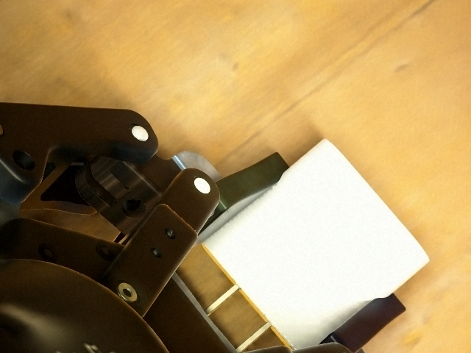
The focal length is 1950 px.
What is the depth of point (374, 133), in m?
0.52
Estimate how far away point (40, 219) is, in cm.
52.1
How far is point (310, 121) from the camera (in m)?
0.52
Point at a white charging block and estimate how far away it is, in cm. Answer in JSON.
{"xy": [311, 215], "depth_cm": 49.2}
